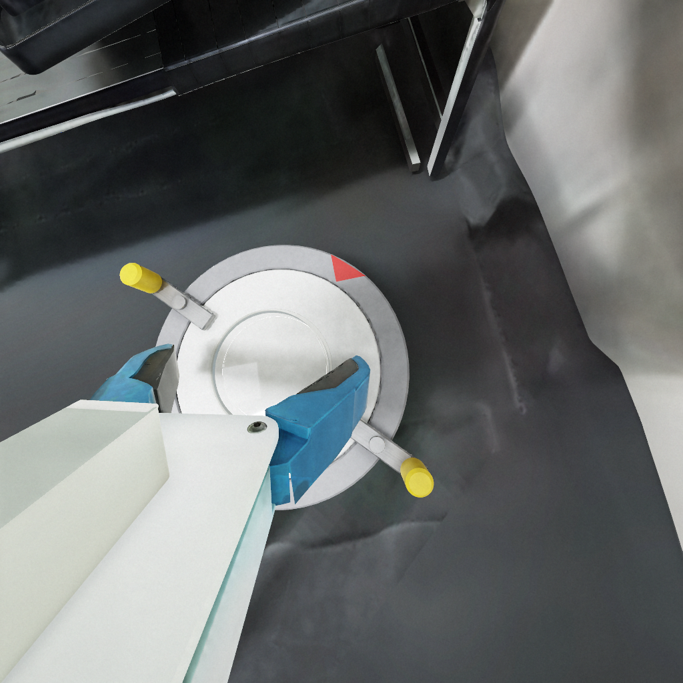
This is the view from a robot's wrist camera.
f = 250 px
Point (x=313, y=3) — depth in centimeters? 13.5 cm
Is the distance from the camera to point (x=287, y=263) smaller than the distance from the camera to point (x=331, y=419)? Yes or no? No
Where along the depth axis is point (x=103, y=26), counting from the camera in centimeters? 10.9 cm
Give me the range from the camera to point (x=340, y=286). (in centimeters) 21.1 cm
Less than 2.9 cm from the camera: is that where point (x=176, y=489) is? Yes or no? No
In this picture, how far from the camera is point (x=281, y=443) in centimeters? 9.9 cm
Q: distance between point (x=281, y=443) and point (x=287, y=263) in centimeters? 16.0 cm
